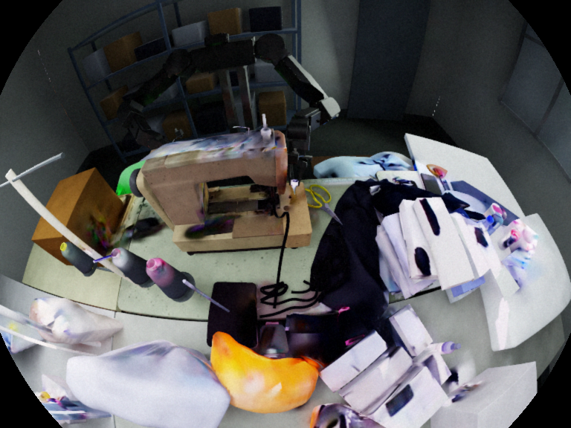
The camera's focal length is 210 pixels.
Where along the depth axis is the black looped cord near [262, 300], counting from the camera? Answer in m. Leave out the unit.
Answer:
0.63
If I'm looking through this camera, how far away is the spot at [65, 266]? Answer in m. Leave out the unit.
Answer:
0.68
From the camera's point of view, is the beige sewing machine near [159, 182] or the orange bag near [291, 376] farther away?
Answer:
beige sewing machine
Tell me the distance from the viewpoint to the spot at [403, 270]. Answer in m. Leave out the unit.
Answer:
0.55
